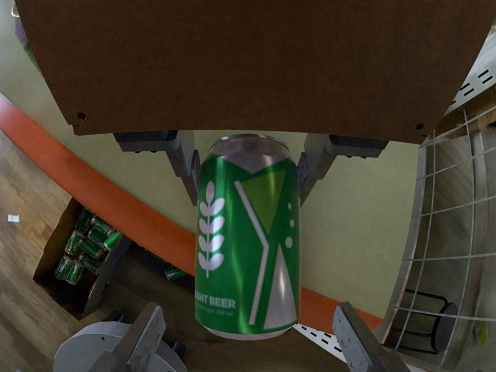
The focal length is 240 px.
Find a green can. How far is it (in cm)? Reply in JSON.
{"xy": [233, 235], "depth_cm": 11.0}
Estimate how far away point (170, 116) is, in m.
0.077
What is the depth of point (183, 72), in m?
0.063
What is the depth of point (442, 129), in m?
0.276
